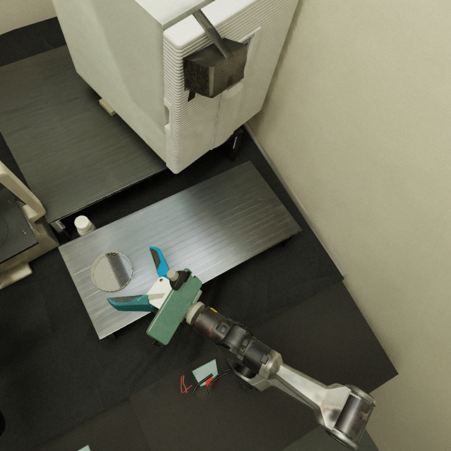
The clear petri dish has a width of 10.2 cm.
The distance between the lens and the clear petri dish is 93.4 cm.
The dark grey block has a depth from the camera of 62.5 cm.
